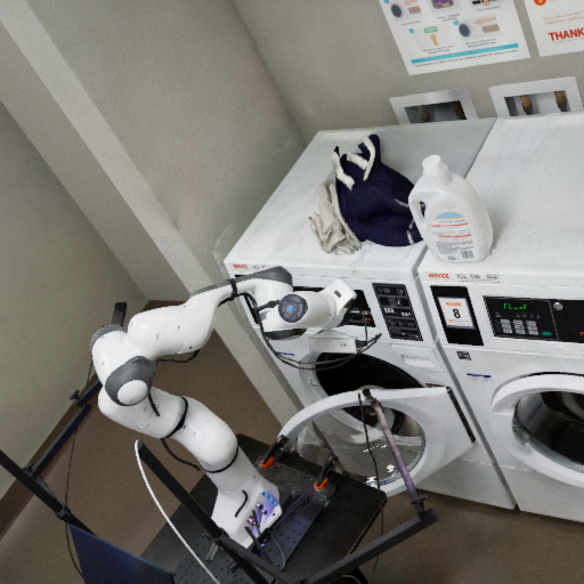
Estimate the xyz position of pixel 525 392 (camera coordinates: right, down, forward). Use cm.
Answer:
(62.1, 26.9, 235.6)

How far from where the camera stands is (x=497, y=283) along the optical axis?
2.207 meters

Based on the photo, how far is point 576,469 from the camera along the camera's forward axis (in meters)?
2.564

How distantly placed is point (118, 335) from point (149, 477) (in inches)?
79.80

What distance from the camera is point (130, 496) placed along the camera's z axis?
152.13 inches

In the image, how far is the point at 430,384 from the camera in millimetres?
2621

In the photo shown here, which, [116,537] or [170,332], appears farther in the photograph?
[116,537]

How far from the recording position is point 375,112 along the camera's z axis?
3.039 metres

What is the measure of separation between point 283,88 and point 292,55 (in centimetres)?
15.8

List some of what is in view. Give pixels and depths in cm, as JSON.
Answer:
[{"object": "translucent white detergent bottle", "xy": [453, 224], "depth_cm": 218.3}, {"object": "beige cloth", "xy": [332, 218], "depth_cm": 256.3}, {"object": "navy blue cloth", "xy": [367, 213], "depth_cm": 246.1}]

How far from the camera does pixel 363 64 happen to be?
2910 millimetres

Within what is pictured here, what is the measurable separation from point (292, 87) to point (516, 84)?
0.806m

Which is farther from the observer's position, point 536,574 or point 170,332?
point 536,574

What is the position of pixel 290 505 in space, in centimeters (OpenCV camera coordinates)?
(-0.5, 58.0, 239.8)

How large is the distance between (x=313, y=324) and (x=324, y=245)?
544mm

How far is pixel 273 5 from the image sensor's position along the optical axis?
2.892 metres

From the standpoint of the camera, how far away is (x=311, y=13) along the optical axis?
2847mm

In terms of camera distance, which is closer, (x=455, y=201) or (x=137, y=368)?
(x=137, y=368)
